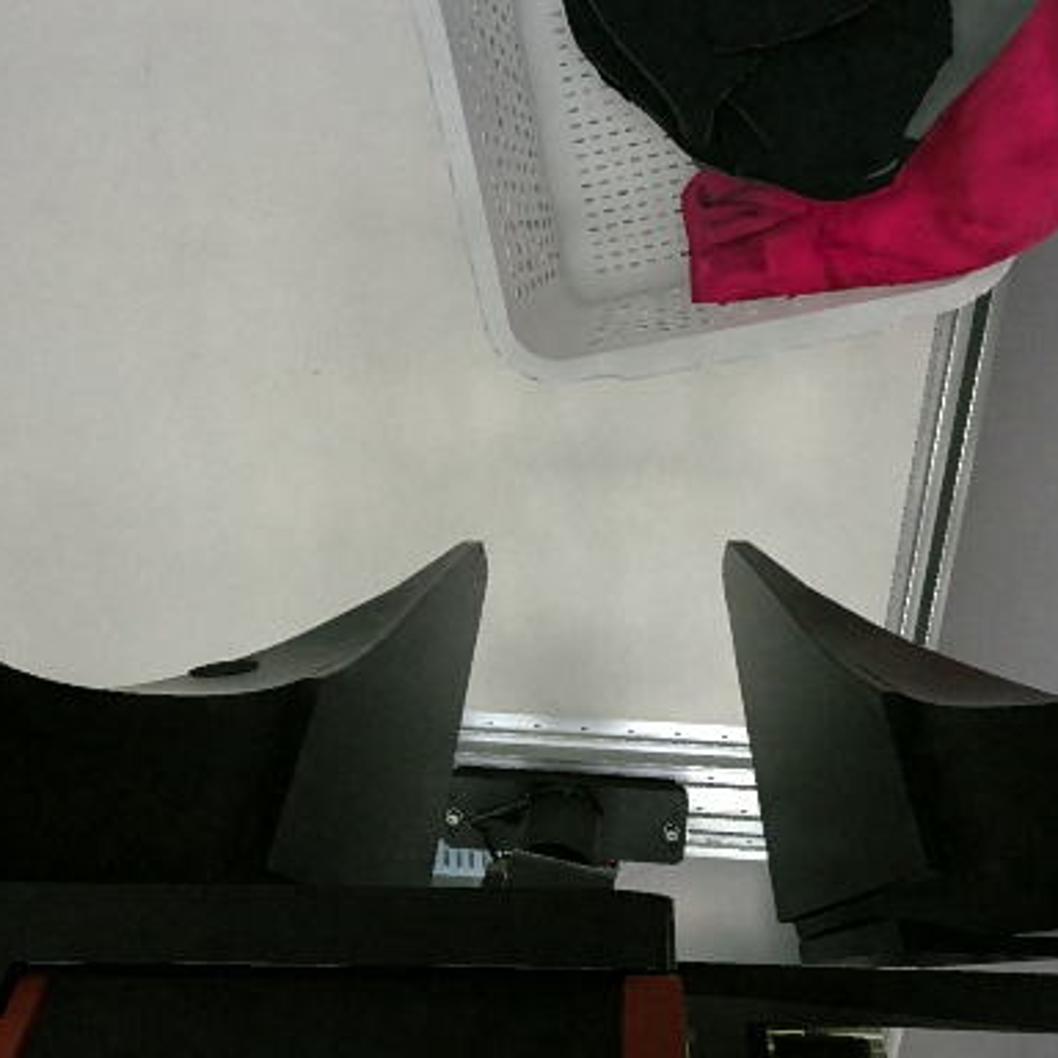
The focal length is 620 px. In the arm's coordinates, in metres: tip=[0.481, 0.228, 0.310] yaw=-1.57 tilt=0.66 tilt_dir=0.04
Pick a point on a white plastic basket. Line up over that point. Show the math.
White plastic basket: at (519, 332)
Where the gripper would land: (626, 416)
Error right in the image ≈ -0.054 m
Error up in the image ≈ 0.053 m
Image right, in the arm's axes = (cos(yaw), sin(yaw)) = (cos(-1.57), sin(-1.57)) = (0.001, -1.000)
Image up, in the arm's axes = (-sin(yaw), cos(yaw)) = (1.000, 0.001)
Move = error right · image right + error up · image up = -0.054 · (0.001, -1.000) + 0.053 · (1.000, 0.001) = (0.053, 0.054) m
New position = tip + move = (0.481, 0.228) + (0.053, 0.054) = (0.534, 0.282) m
Distance to move = √(0.053² + 0.054²) = 0.076 m
Lined up before the move (within 0.02 m)? 0.076 ≥ 0.02, so no
